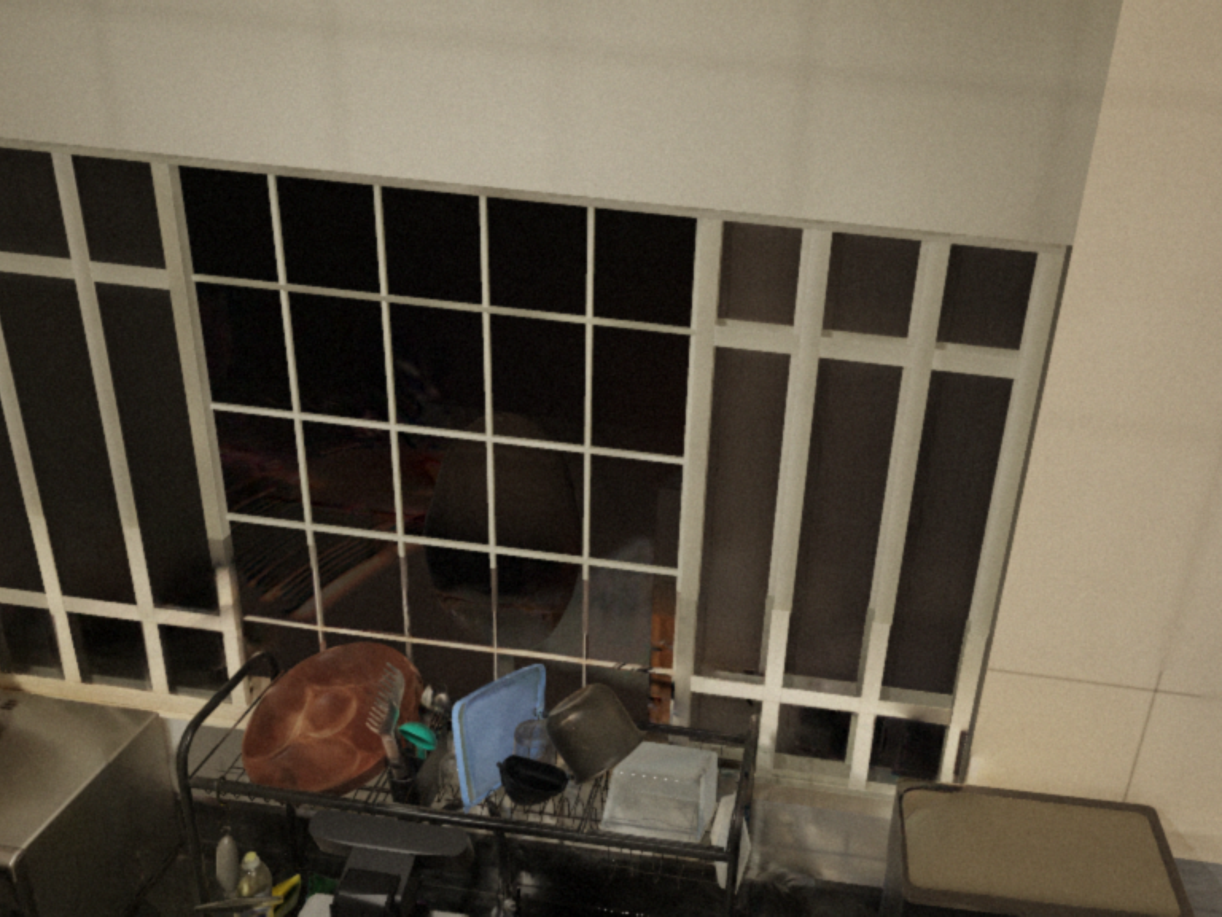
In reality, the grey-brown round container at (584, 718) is 0.12 meters wide.
